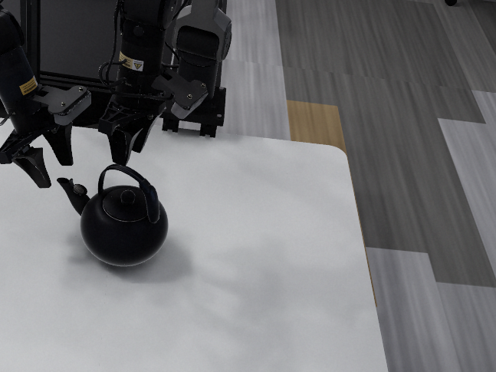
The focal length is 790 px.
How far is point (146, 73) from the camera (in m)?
1.063
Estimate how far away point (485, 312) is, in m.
2.315
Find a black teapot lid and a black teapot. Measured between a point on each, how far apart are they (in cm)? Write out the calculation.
Black teapot lid: pixel (126, 207), depth ≈ 119.3 cm
Black teapot: pixel (106, 240), depth ≈ 117.3 cm
Difference across the image ≈ 5.5 cm
Depth difference = 119.3 - 117.3 = 2.0 cm
Distance = √(difference across the image² + depth difference²) = √(5.5² + 2.0²) = 5.9 cm
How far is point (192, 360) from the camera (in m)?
1.107
